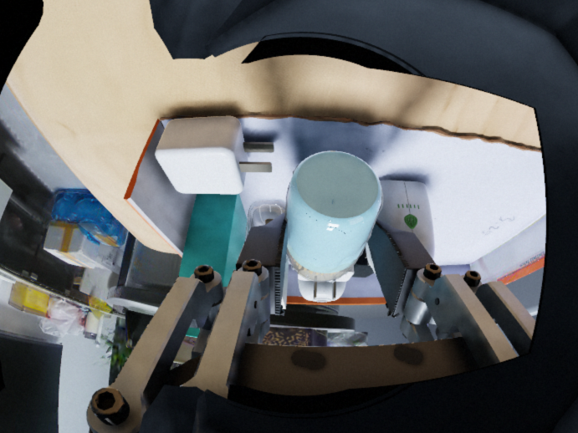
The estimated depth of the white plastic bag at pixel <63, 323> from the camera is 93.5 cm.
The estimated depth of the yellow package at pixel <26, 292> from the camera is 76.5 cm.
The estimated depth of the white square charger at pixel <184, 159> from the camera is 10.9 cm.
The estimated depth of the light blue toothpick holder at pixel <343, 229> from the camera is 9.4 cm.
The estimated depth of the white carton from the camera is 77.5 cm.
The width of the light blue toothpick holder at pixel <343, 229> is 3.6 cm.
